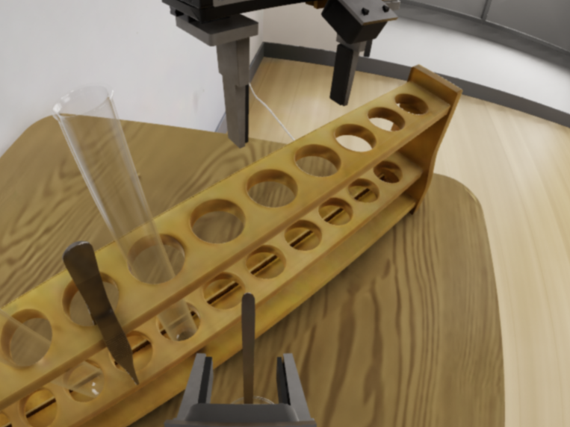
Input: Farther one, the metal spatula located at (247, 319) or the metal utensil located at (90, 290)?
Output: the metal spatula
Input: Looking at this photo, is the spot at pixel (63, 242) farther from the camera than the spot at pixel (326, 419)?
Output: yes
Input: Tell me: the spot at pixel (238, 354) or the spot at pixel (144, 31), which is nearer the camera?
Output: the spot at pixel (238, 354)
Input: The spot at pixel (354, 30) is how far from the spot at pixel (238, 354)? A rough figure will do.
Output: 9 inches
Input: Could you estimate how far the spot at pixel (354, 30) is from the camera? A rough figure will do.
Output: 6 inches
